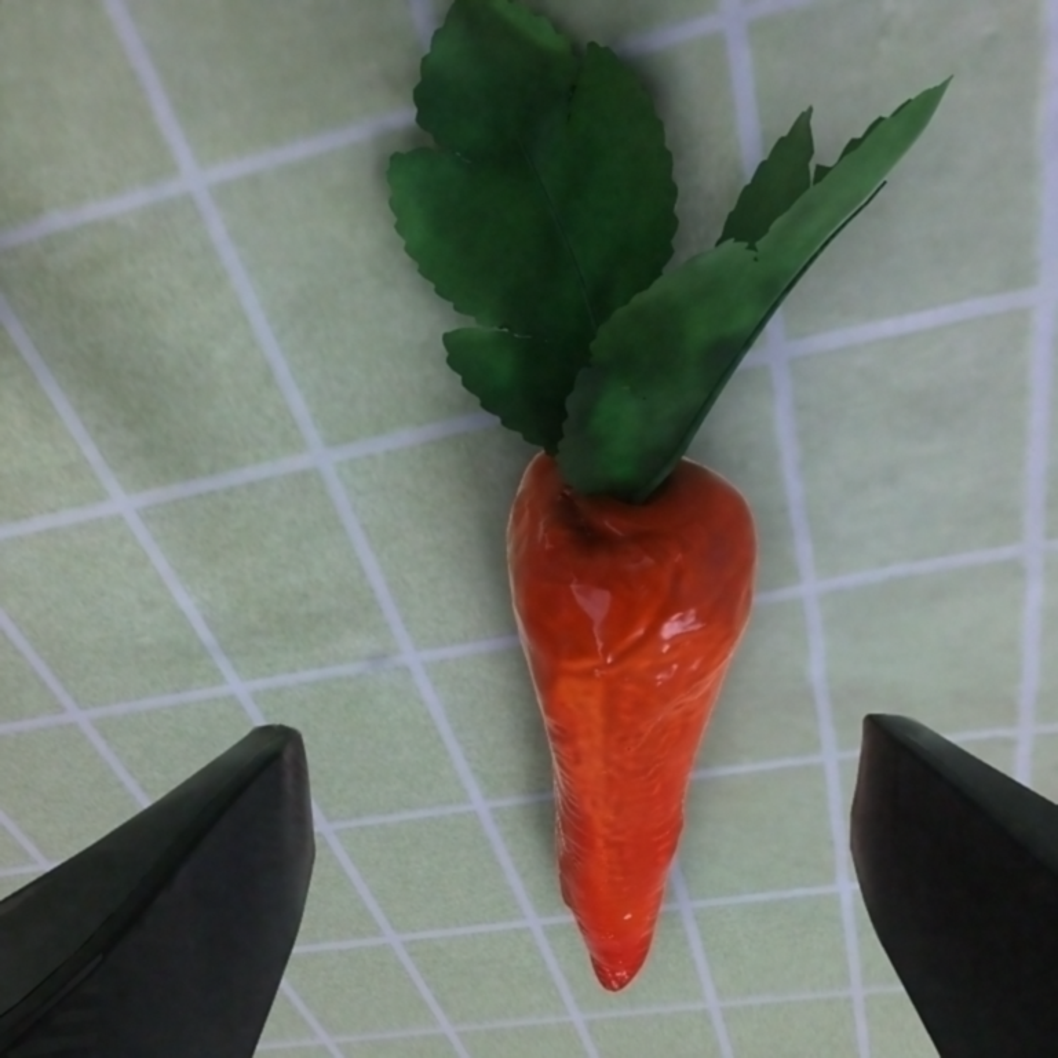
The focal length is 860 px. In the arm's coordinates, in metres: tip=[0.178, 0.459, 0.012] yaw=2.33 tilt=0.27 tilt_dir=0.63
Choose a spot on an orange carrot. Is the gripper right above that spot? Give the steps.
Orange carrot: pixel (590, 283)
Spot straight below the gripper: (580, 690)
Gap right in the image: about 0.001 m
Gap up in the image: about 0.054 m
Image right, in the arm's axes = (cos(yaw), sin(yaw)) = (cos(2.33), sin(2.33)) = (-0.688, 0.725)
Image up, in the arm's axes = (-sin(yaw), cos(yaw)) = (-0.725, -0.688)
Move = gap right * image right + gap up * image up = 0.001 * (-0.688, 0.725) + 0.054 * (-0.725, -0.688) = (-0.040, -0.036) m
Goal = tip + move = (0.178, 0.459) + (-0.040, -0.036) = (0.138, 0.423) m
Length of the move = sqrt((-0.040)^2 + (-0.036)^2) = 0.054 m
Lined up (within 0.02 m)? 0.054 >= 0.02, so no
